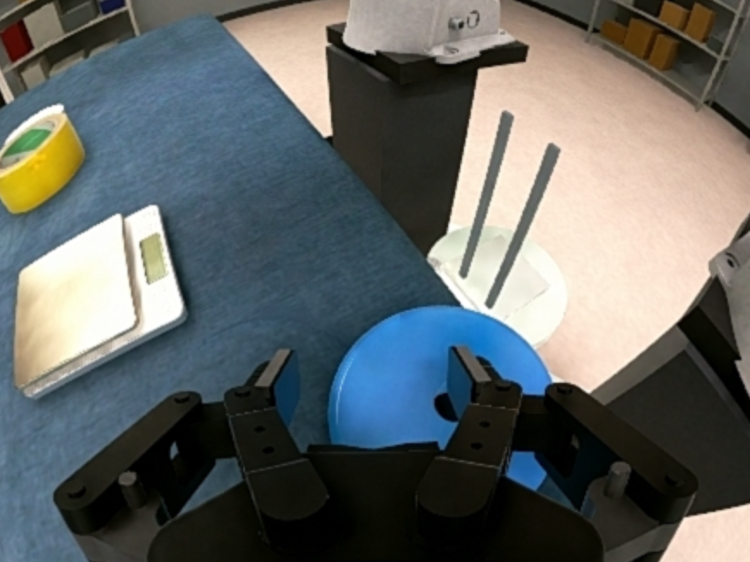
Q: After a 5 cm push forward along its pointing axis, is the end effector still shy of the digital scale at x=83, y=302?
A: No.
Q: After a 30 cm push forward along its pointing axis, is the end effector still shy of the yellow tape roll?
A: No.
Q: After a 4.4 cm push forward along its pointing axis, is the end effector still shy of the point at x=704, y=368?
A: No.
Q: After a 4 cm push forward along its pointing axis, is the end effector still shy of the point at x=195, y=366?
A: No.
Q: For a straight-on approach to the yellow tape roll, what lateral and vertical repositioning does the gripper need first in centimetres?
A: Left by 30.2 cm; up by 13.0 cm.
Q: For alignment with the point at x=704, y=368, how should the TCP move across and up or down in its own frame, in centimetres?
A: Right by 21.2 cm; down by 2.3 cm.
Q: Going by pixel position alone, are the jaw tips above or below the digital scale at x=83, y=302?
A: Below.
